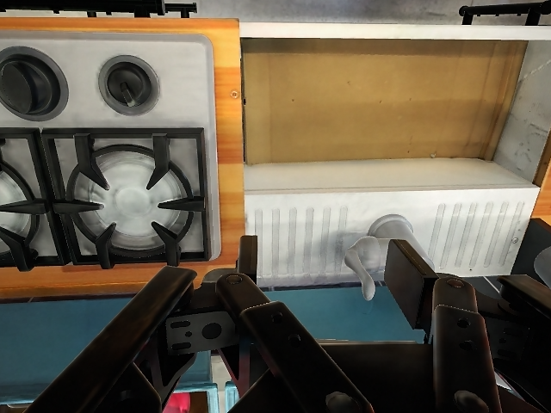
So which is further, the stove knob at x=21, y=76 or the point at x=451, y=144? the point at x=451, y=144
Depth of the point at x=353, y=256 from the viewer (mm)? 363 mm
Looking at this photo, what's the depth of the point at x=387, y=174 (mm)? 450 mm
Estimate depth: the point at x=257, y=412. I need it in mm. 76 mm
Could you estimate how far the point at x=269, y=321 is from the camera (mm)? 94 mm
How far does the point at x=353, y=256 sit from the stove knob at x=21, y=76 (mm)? 316 mm
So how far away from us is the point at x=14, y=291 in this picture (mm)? 412 mm
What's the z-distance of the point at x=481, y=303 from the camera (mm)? 124 mm
